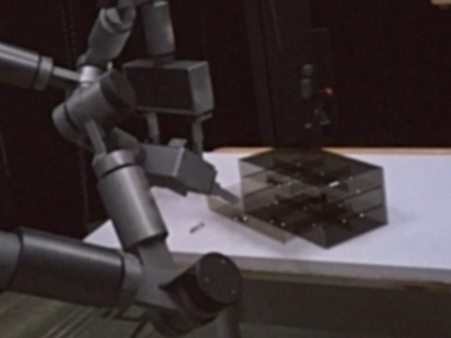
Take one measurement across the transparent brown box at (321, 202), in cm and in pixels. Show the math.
Actual size: about 27.9 cm
Edge pixels: (239, 178), (388, 222)
Size in the image = sqrt((388 - 239)^2 + (222 - 178)^2) = 155 px
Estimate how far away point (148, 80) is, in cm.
152.2
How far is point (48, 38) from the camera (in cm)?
267.1
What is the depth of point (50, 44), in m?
2.679
